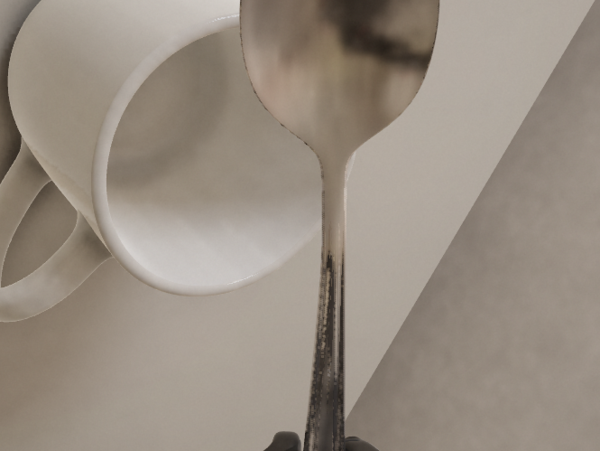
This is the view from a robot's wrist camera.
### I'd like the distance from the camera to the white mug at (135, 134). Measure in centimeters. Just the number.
25.9

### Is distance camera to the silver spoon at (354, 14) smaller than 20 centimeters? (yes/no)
yes

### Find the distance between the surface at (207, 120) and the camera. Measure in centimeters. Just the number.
26.6

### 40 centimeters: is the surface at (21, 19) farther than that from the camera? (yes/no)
no

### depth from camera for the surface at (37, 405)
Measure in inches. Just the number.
11.6

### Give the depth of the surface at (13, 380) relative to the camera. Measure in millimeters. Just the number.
282

